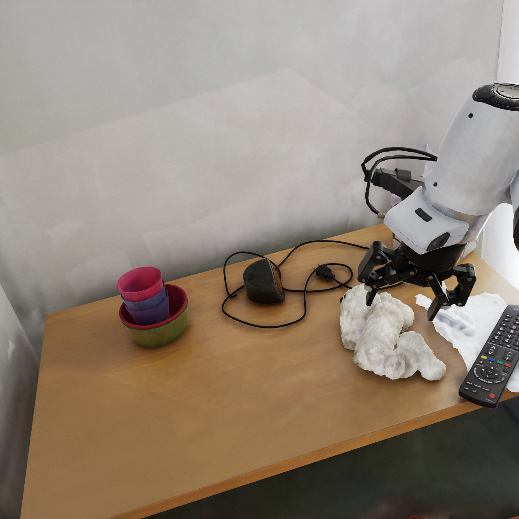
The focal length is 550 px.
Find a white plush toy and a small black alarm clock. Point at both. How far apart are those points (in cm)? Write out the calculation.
White plush toy: pixel (372, 325), depth ≈ 80.0 cm
Small black alarm clock: pixel (266, 276), depth ≈ 98.1 cm
Offset across the image ≈ 16.4 cm
Depth offset = 98.1 − 80.0 = 18.1 cm
Straight-line distance = √(offset across the image² + depth offset²) = √(16.4² + 18.1²) = 24.4 cm
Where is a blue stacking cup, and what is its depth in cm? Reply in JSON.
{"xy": [136, 306], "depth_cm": 90.3}
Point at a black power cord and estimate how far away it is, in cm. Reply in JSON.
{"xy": [322, 272], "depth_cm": 101.2}
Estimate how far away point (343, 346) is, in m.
0.865
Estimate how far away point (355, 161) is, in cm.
106.8
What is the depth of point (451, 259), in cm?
68.8
